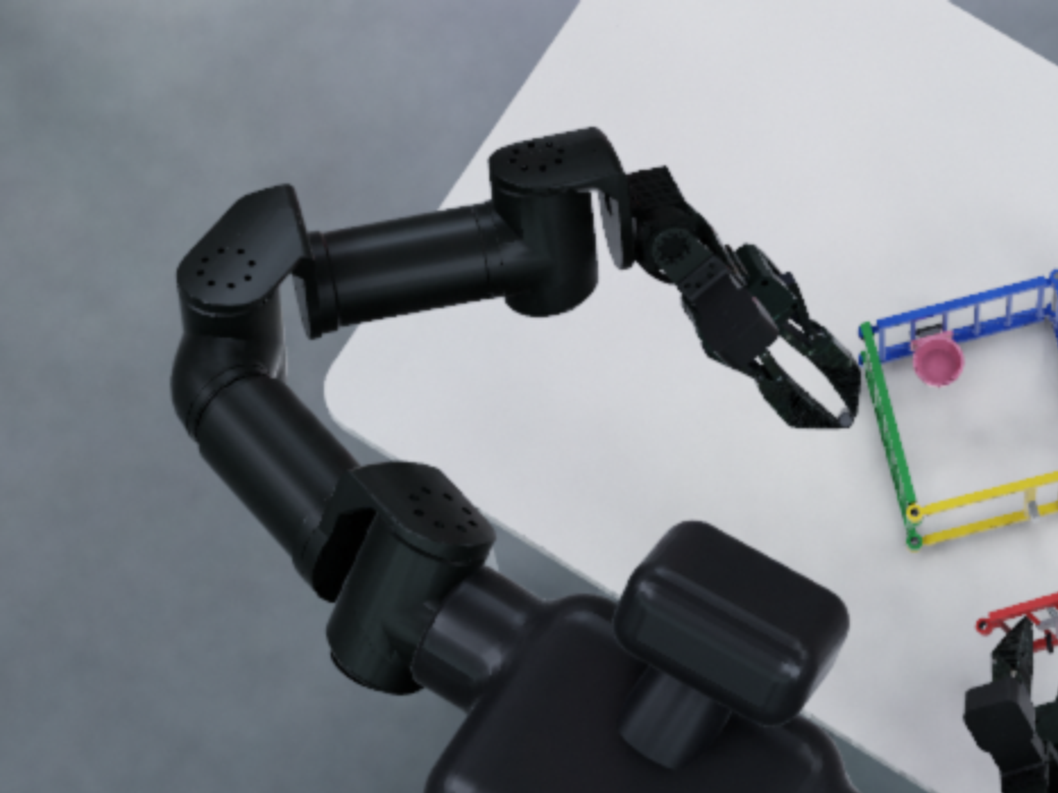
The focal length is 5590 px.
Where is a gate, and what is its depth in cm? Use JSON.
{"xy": [1013, 517], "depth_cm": 472.5}
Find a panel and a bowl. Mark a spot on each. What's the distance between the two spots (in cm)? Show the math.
Panel: pixel (873, 388), depth ~ 473.7 cm
Bowl: pixel (943, 352), depth ~ 474.3 cm
Gap in the image plane ~ 6.7 cm
Depth gap = 474.3 - 473.7 = 0.6 cm
Straight-line distance = sqrt(gap in the image plane**2 + depth gap**2) = sqrt(6.7**2 + 0.6**2) = 6.7 cm
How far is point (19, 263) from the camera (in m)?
5.649
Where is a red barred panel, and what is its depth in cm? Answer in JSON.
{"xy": [1050, 642], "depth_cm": 464.0}
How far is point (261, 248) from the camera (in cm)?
422.7
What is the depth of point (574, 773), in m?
3.968
